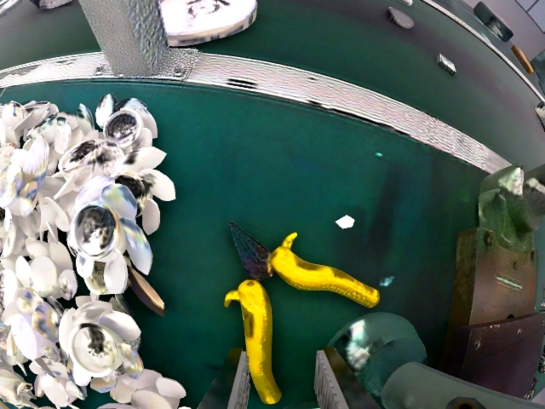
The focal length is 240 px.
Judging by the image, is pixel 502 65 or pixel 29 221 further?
pixel 502 65

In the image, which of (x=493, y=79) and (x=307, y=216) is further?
(x=493, y=79)

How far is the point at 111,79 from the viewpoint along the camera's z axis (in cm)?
16.0

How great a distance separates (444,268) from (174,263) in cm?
20.3

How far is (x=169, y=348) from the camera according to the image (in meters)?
0.119

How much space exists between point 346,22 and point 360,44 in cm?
4.6

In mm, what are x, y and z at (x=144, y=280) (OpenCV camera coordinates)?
(-65, 39, 107)

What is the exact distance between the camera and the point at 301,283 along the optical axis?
0.128m

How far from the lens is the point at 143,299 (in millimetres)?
112

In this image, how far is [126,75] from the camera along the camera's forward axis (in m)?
0.158

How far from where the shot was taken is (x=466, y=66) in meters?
0.265

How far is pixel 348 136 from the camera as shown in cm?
17.3

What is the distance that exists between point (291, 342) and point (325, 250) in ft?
0.206

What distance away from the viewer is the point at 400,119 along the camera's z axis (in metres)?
0.185

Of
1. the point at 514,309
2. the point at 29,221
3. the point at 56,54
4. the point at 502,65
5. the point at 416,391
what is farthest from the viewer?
the point at 502,65

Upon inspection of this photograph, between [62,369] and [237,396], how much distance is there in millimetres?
144

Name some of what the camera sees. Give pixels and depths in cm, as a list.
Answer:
- yellow curved handle [322,277]: 13.0 cm

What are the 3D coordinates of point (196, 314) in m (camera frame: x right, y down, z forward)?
(-0.045, 0.065, 0.128)
